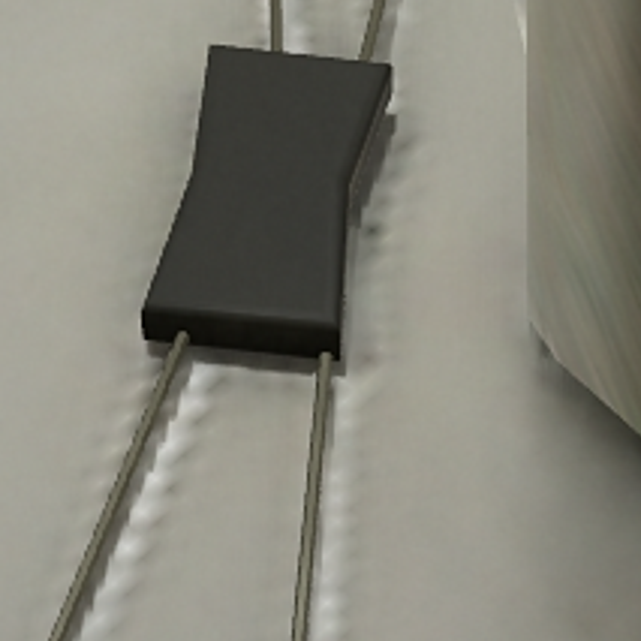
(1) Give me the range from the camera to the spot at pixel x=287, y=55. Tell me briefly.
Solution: 0.288 m.
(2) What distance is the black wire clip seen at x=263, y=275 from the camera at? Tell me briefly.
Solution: About 0.271 m.
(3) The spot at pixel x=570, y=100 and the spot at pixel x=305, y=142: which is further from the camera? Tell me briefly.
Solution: I think the spot at pixel x=305, y=142.
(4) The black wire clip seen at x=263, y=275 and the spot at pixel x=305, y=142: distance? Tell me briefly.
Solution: My estimate is 0.017 m.
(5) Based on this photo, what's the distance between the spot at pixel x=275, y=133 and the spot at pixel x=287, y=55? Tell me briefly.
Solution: The distance is about 0.010 m.
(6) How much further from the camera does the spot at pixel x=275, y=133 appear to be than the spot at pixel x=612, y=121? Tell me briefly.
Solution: 0.042 m, approximately.
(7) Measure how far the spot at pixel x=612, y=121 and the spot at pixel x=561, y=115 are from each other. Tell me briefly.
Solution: Around 0.007 m, point to point.
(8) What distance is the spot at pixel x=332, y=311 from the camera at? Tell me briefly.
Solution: Somewhere near 0.268 m.
